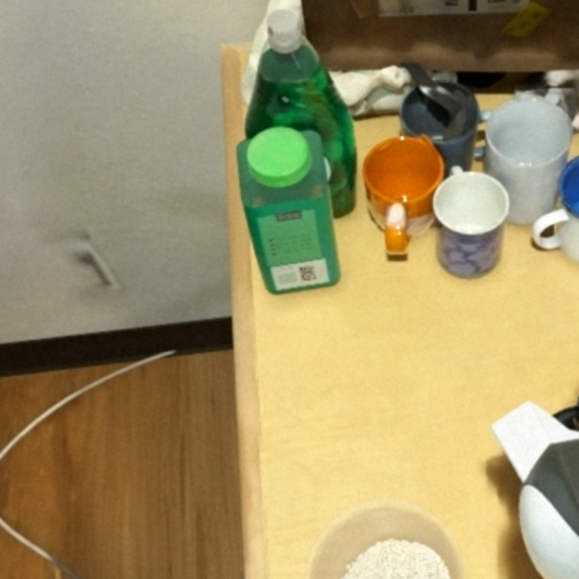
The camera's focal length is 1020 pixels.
Q: Along the viewing direction, how far away is pixel [252, 447], in centimetres?
A: Somewhere near 103.2 centimeters.
Q: How far into the scene is the purple patterned mug located at [462, 212], counting from the camera, in centimetres?
A: 111.3 centimeters from the camera.
Q: What's the z-distance of pixel [332, 428] from the camera, in centimetres?
A: Depth: 103.1 centimeters.
Q: distance from camera to pixel [112, 469], in centimetres?
A: The camera is 189.1 centimeters from pixel [112, 469].
Q: Camera-to-pixel [288, 526] range, in centimetres?
A: It's about 98.4 centimeters away.
Q: Would you say pixel [398, 493] sits under 230 centimeters away from the camera?
A: Yes
Q: How far away does pixel [515, 193] sit from the point where this was shot, in centimetres?
A: It's roughly 106.8 centimeters from the lens.
